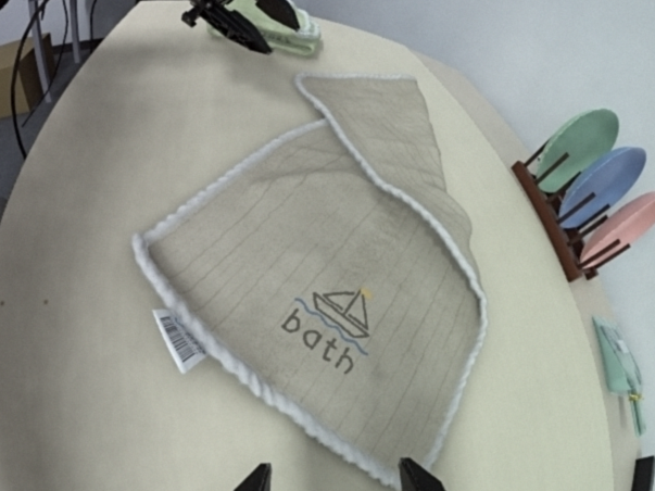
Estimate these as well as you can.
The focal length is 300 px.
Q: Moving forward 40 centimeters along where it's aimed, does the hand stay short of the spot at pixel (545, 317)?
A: No
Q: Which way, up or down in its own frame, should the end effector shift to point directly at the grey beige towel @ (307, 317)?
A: Up
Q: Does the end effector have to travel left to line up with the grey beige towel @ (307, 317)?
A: Yes
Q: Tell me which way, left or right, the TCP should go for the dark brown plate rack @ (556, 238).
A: Right
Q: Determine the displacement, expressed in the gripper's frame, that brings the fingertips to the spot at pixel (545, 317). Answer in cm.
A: Right: 24.8 centimeters, down: 4.1 centimeters, forward: 16.8 centimeters
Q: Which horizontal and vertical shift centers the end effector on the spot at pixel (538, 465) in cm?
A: Right: 19.2 centimeters, down: 13.1 centimeters
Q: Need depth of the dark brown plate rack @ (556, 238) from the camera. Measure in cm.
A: 34.1 centimeters
